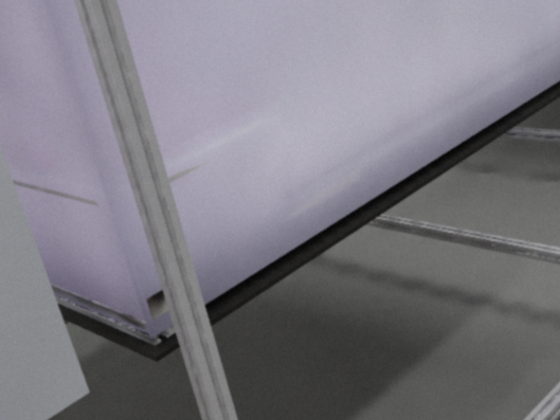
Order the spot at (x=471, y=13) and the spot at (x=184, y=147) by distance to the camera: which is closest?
spot at (x=184, y=147)
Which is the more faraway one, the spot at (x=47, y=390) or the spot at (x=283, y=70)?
spot at (x=283, y=70)
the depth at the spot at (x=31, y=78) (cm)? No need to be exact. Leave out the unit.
98
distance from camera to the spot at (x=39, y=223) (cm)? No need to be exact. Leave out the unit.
114
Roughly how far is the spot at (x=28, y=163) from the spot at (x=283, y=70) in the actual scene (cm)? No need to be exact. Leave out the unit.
34
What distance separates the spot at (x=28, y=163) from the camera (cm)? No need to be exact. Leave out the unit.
108
